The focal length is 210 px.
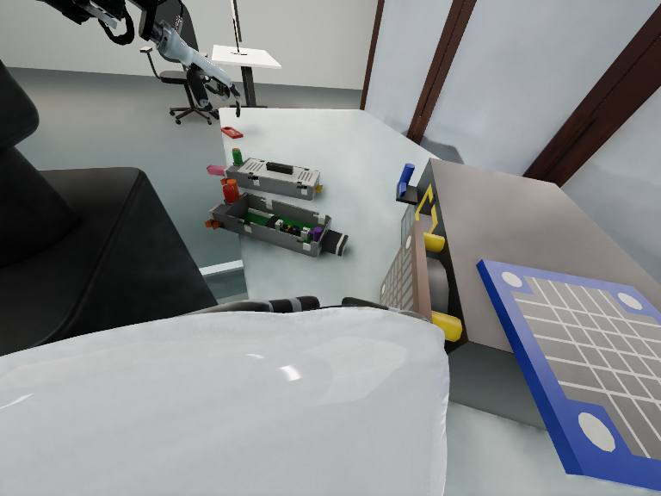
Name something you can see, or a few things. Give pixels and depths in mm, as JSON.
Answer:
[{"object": "cover", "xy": [281, 174], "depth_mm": 417}, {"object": "blue square plate", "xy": [596, 407], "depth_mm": 101}]

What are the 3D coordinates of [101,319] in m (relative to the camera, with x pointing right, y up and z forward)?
(-0.287, -0.089, 0.265)

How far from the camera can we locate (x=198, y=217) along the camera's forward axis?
158.6 centimetres

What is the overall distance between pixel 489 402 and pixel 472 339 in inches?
4.50

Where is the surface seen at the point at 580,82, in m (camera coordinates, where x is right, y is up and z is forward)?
(0.475, 0.315, 0.401)

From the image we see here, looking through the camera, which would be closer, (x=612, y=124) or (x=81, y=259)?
(x=81, y=259)

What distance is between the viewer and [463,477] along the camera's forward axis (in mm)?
175

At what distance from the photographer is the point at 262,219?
1.190 ft

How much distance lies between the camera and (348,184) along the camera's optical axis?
0.482 metres

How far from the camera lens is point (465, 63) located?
24.41 inches

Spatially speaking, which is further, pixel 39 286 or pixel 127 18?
pixel 127 18

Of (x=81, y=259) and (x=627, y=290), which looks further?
(x=81, y=259)

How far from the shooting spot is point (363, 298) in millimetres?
281

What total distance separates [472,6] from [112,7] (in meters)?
0.833

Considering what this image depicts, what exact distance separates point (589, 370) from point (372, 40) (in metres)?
1.415

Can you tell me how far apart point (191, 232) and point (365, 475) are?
1751 millimetres

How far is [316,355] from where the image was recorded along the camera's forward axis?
0.033 metres

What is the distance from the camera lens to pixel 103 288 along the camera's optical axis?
276 mm
